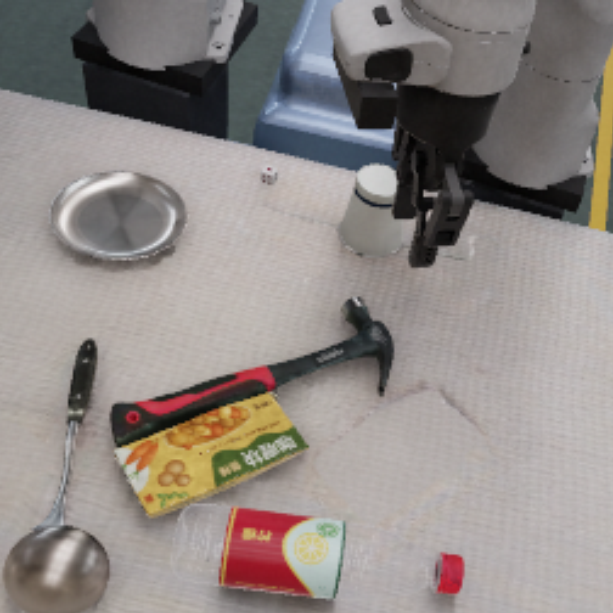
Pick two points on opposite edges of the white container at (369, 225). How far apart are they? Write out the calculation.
Actual size ≈ 9.9 cm
Edges: (360, 168), (375, 257)
Apparent size = √((375 − 360)² + (257 − 168)²) = 90 px
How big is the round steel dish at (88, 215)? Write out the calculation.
Actual size ≈ 13.8 cm
Edges: (49, 215), (186, 215)
Apparent size = 186 − 49 = 137 px
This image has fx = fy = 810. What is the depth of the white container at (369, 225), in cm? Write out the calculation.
Depth = focal length × actual size ÷ apparent size = 810 × 9.9 ÷ 90 = 89.1 cm
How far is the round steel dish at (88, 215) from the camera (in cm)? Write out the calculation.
Depth = focal length × actual size ÷ apparent size = 810 × 13.8 ÷ 137 = 81.6 cm
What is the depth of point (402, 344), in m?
0.841
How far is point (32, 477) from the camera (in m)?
0.674
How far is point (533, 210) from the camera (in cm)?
103.3
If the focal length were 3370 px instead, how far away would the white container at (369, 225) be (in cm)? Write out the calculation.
Depth = focal length × actual size ÷ apparent size = 3370 × 9.9 ÷ 90 = 370.7 cm
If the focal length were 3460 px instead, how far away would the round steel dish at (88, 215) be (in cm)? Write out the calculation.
Depth = focal length × actual size ÷ apparent size = 3460 × 13.8 ÷ 137 = 348.5 cm
